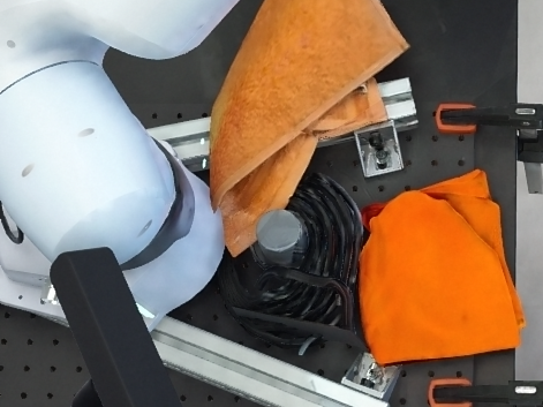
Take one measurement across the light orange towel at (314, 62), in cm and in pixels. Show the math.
Actual size: about 22.3 cm
Endpoints: (209, 160), (381, 2)
Apparent size = sqrt((381 - 209)^2 + (160 - 2)^2) = 234 px
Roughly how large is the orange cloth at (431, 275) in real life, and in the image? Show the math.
Actual size: about 16.1 cm
Endpoints: (412, 190), (451, 358)
Apparent size = sqrt((451 - 412)^2 + (358 - 190)^2) = 172 px
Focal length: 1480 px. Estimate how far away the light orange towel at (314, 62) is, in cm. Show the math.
Depth = focal length * actual size / apparent size = 1480 * 22.3 / 234 = 141.0 cm
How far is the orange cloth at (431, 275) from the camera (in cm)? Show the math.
Depth = focal length * actual size / apparent size = 1480 * 16.1 / 172 = 138.5 cm
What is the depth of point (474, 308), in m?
1.350
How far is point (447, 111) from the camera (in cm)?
141.5
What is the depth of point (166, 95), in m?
1.485
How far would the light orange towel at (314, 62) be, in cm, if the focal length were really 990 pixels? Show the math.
Depth = focal length * actual size / apparent size = 990 * 22.3 / 234 = 94.3 cm
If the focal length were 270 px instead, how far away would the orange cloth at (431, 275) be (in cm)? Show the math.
Depth = focal length * actual size / apparent size = 270 * 16.1 / 172 = 25.3 cm
